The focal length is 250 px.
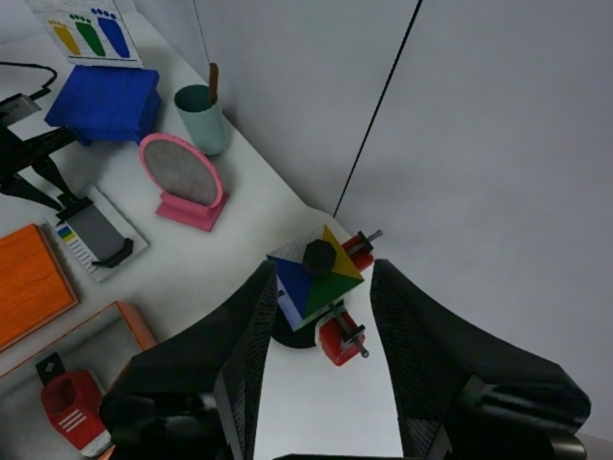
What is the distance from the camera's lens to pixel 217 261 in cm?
40.9

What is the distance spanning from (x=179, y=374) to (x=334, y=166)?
1.154 ft

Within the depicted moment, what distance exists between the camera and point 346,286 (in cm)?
21.5

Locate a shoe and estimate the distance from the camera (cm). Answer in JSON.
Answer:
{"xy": [65, 414], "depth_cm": 27.8}

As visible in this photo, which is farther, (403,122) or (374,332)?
(374,332)

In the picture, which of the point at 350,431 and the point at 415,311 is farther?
the point at 350,431

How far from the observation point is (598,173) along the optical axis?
153 millimetres

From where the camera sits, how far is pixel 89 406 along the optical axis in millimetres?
288

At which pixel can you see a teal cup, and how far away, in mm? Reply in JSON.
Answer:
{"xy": [206, 136], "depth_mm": 444}

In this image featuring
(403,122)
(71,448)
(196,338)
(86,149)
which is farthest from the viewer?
(86,149)

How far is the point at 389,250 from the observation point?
1.251ft

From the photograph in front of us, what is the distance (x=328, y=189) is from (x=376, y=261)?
12.73 inches

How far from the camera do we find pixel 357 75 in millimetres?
250

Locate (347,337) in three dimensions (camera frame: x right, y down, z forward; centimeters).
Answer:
(3.4, 8.8, 20.5)

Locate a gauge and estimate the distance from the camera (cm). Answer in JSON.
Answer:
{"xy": [87, 232], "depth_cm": 40.2}

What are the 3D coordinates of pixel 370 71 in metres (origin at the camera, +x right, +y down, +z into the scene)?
(0.061, -0.151, 0.236)

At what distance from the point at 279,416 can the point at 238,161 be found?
43.2cm

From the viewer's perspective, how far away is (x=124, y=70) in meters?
0.49

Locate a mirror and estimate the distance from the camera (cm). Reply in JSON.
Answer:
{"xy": [178, 168], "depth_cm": 37.4}

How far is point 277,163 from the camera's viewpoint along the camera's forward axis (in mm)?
526
